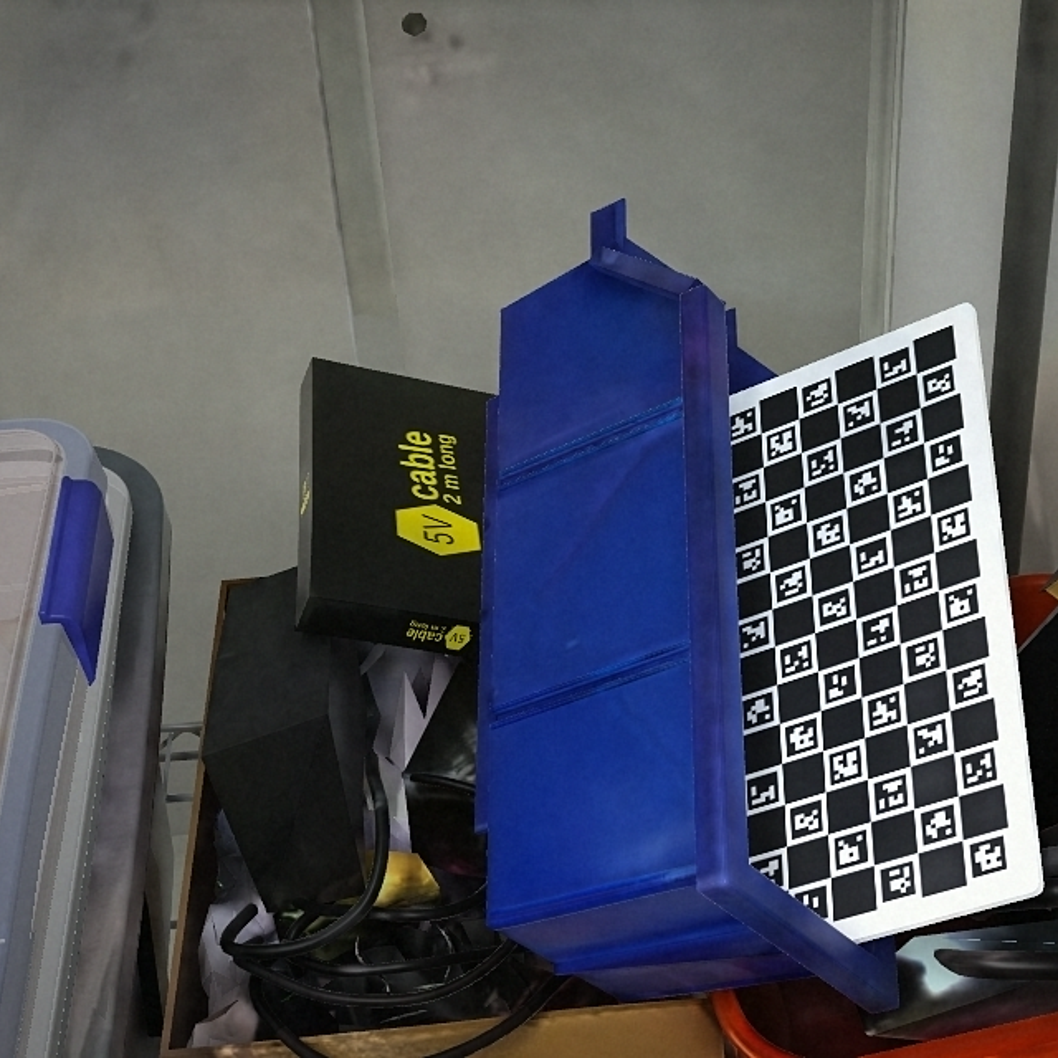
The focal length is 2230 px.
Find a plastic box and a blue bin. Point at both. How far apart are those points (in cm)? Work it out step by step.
Plastic box: pixel (42, 924), depth ≈ 86.8 cm
Blue bin: pixel (652, 774), depth ≈ 87.9 cm
Offset in the image plane ≈ 24.4 cm
Depth offset = 87.9 - 86.8 = 1.1 cm
Distance = sqrt(offset in the image plane^2 + depth offset^2) = sqrt(24.4^2 + 1.1^2) = 24.4 cm
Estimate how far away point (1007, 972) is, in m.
0.925
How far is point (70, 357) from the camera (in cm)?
192.1
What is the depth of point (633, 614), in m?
0.923
